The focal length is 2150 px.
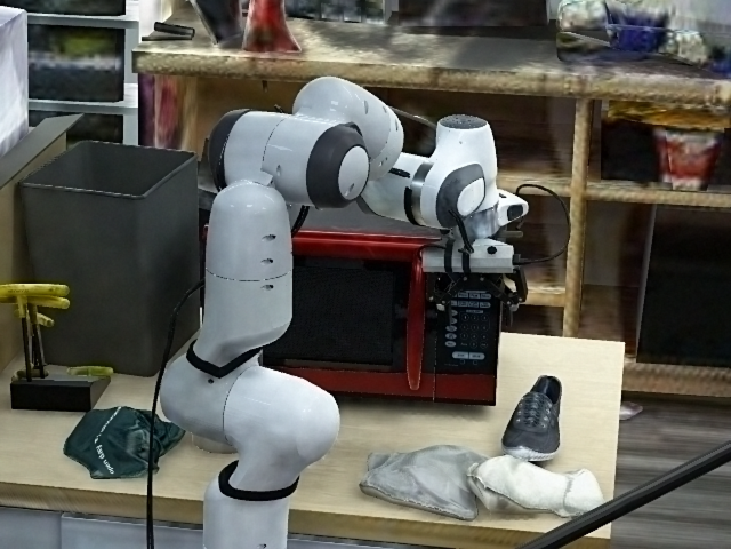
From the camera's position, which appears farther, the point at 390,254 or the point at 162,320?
the point at 162,320

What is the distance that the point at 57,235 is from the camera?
353.5cm

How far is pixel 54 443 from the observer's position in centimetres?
329.6

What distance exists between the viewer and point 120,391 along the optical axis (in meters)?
3.507

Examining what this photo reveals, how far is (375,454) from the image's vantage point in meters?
3.281

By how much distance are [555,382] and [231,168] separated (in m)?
0.920

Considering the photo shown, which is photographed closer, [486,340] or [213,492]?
[213,492]

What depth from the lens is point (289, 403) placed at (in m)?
2.700

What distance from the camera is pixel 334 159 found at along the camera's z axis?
2.653 meters

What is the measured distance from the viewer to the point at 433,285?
3234mm

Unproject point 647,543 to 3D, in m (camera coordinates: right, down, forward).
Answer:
(0.661, 0.632, 5.050)

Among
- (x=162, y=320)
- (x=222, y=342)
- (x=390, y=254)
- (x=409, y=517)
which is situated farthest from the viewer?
(x=162, y=320)

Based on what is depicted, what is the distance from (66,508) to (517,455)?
26.72 inches

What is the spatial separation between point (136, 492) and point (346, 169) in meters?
0.721

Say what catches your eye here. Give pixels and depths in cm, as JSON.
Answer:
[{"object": "cream cloth", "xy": [513, 488], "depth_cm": 309.0}, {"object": "dark gray sneaker", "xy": [541, 431], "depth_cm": 329.5}]

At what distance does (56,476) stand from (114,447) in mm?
96

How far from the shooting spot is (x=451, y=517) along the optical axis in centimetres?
308.9

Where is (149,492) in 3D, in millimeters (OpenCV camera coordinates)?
(-291, 293, 2895)
